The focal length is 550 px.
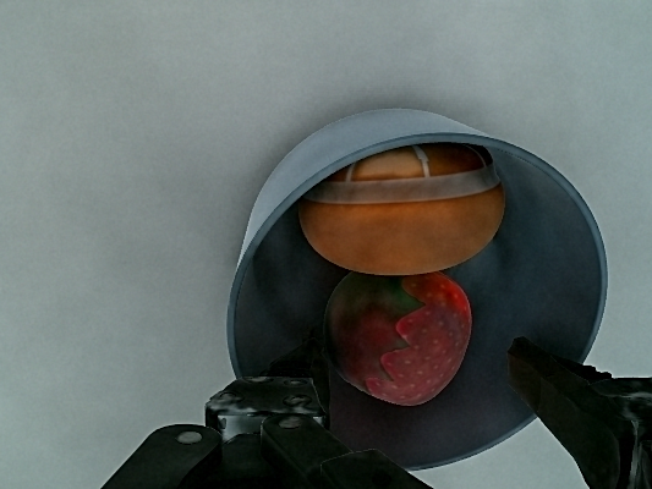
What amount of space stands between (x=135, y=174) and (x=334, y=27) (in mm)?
81

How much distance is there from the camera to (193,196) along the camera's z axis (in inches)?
7.42

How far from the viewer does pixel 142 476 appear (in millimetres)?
85

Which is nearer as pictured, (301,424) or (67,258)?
(301,424)

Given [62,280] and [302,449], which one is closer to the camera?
[302,449]

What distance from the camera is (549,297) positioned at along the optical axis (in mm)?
187

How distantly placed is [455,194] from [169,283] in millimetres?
113

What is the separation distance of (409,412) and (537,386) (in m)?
0.053

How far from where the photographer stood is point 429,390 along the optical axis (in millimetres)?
183

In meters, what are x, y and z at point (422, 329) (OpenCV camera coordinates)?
(0.029, 0.026, 0.170)

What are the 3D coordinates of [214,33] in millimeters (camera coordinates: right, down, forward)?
(-34, -65, 168)

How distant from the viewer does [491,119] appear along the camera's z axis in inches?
7.64

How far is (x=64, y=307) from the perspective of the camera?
198mm

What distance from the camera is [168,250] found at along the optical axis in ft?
0.640

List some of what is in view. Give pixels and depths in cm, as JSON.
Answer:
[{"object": "red fruit", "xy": [371, 313], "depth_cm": 16.8}]

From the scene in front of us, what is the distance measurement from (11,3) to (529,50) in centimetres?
16.2

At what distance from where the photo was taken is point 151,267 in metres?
0.197

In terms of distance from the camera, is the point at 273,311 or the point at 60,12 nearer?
the point at 60,12
